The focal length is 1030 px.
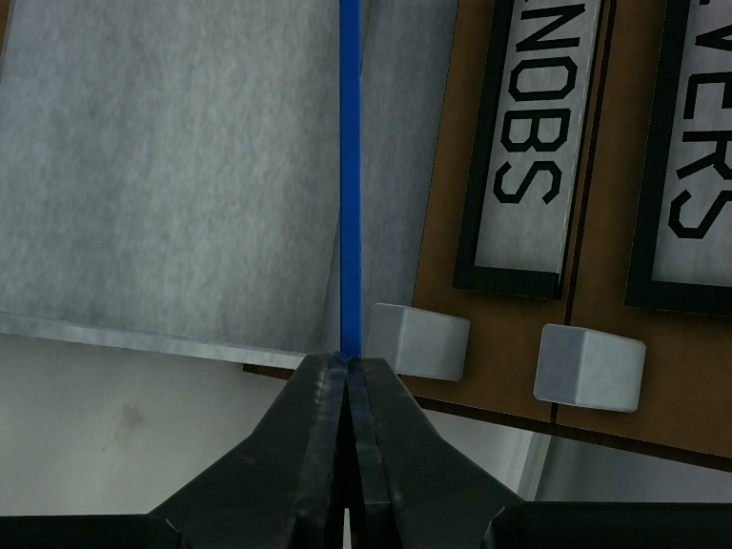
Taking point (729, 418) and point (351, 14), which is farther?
point (729, 418)

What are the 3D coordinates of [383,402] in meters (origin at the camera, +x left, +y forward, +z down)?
(-0.002, 0.121, 0.015)

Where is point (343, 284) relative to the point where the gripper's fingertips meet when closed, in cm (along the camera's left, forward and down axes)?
(0.1, 0.5, -0.9)

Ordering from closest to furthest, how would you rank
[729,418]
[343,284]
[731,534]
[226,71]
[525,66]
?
[731,534]
[343,284]
[729,418]
[525,66]
[226,71]

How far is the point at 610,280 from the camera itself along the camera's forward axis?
29.7 cm

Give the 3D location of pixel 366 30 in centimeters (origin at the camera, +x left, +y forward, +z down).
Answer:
(0.0, 39.8, -9.4)

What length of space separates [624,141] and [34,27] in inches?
6.84

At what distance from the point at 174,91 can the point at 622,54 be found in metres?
0.140

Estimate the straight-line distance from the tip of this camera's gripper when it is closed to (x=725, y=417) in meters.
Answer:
0.161

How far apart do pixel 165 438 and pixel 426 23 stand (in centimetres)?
18.0

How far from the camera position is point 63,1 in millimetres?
301

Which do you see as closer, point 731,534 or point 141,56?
point 731,534

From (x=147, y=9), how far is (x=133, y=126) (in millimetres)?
37

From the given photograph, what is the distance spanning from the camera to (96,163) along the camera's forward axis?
313 millimetres

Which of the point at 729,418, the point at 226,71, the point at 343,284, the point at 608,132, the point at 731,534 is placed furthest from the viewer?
the point at 226,71

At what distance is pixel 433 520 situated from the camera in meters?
0.084

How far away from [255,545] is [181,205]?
0.888 feet

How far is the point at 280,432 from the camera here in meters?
0.108

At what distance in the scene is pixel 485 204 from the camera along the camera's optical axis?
0.328 m

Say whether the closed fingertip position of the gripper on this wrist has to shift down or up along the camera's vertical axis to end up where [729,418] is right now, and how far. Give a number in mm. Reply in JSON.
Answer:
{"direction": "down", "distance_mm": 27}

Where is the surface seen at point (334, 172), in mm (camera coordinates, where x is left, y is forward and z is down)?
(12, 391, -39)

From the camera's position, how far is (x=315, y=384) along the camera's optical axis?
0.418ft

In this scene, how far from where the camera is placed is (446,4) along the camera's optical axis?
1.229 feet

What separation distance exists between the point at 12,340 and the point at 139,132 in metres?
0.078

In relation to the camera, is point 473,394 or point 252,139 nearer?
point 473,394

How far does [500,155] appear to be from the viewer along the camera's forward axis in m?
0.327

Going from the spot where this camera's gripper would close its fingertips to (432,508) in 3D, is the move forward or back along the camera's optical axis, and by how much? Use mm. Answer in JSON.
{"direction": "back", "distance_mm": 56}
